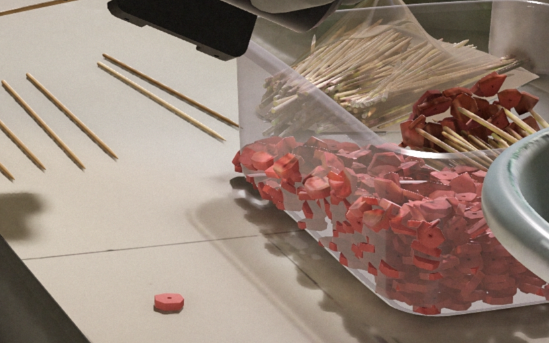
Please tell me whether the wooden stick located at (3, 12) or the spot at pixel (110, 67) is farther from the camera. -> It would be the spot at pixel (110, 67).
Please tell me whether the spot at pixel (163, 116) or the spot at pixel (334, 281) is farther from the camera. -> It would be the spot at pixel (163, 116).
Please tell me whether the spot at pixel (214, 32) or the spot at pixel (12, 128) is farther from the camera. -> It would be the spot at pixel (12, 128).
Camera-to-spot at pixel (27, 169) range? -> About 1.26 metres.
